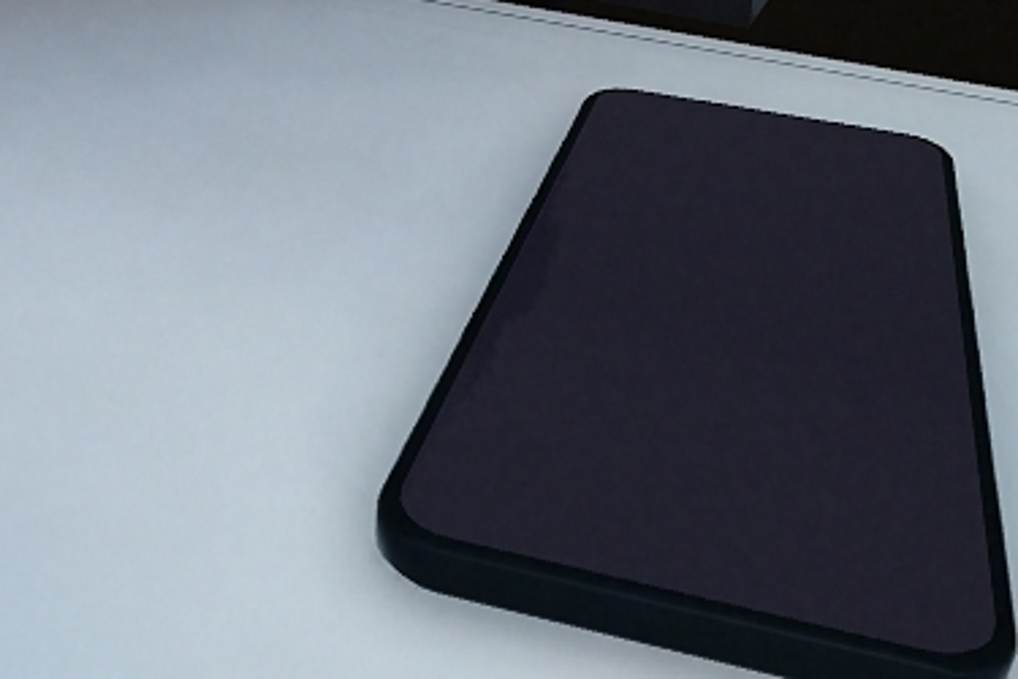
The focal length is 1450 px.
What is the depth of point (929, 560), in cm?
17.5
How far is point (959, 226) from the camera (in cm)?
26.3
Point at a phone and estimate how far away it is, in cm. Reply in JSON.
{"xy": [739, 267], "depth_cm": 24.1}
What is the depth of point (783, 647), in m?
0.162
